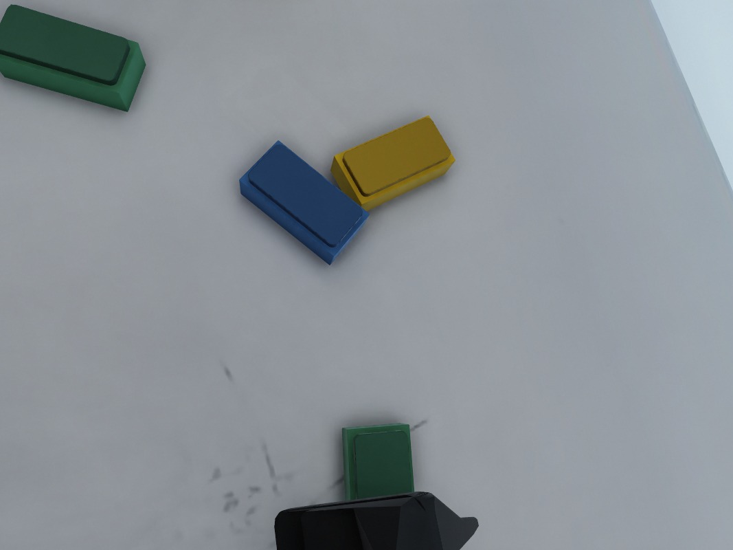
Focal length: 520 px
Estimate how far from the lens the surface at 732,256 is. Report lengths in inches. Answer in JSON.
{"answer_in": 13.6}

need distance the surface at 538,517 to the blue brick at 315,228
Report lengths in inches. Answer in JSON.
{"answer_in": 7.7}

Which of these two is further from the camera: the surface at 535,110, the blue brick at 315,228? Answer in JSON.
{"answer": "surface at 535,110"}

Report the depth value at the yellow brick at 378,157. Report lengths in inches. Answer in JSON.
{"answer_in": 11.3}

Need depth of the surface at 538,517 from the camera. Report lengths in inches. Answer in JSON.
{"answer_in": 11.1}

depth of the surface at 536,443
Report lengths in inches. Answer in JSON.
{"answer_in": 11.5}

Let me know the depth of the surface at 692,287. Report lengths in inches. Answer in JSON.
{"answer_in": 13.2}

